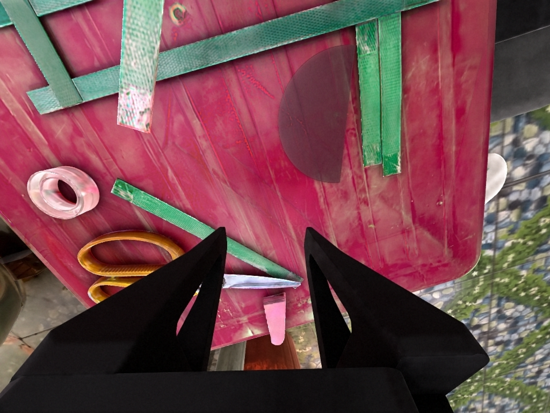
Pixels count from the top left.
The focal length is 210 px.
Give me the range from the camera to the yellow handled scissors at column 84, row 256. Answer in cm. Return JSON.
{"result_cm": 19.3}
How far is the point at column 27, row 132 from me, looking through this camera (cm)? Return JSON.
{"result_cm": 16.1}
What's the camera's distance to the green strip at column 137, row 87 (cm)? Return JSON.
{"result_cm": 9.6}
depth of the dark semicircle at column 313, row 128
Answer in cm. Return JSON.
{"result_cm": 16.8}
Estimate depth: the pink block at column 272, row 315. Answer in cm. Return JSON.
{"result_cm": 23.3}
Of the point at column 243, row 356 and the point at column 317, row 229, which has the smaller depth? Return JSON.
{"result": "point at column 317, row 229"}
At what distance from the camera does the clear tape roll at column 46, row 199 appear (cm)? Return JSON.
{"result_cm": 16.7}
